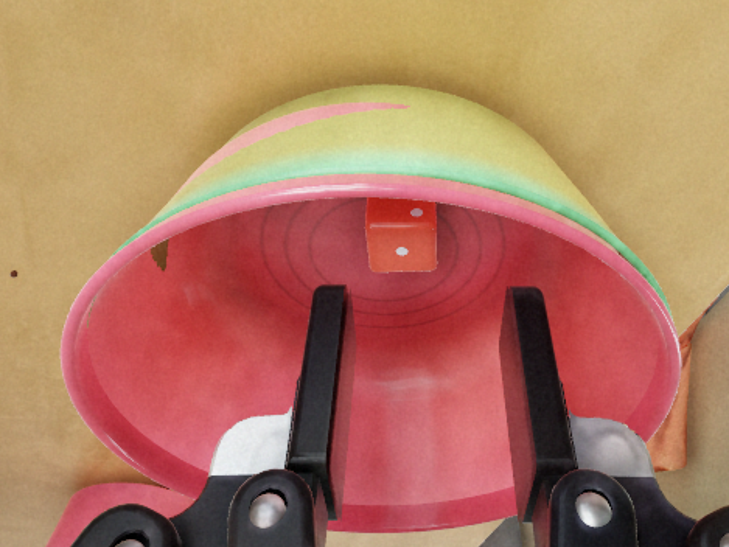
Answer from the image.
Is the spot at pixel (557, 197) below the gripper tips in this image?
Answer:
No.
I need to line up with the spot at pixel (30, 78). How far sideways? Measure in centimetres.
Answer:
That's 8.3 centimetres to the left.
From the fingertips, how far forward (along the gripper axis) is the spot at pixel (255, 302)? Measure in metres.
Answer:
It's 0.028 metres.
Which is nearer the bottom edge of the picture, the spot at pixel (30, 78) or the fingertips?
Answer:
The fingertips are closer to the bottom edge than the spot at pixel (30, 78).
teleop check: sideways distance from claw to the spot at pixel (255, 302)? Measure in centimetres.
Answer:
Estimate: 4.7 centimetres to the left.
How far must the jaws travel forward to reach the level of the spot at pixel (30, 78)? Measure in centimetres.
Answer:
Around 3.2 centimetres to go.
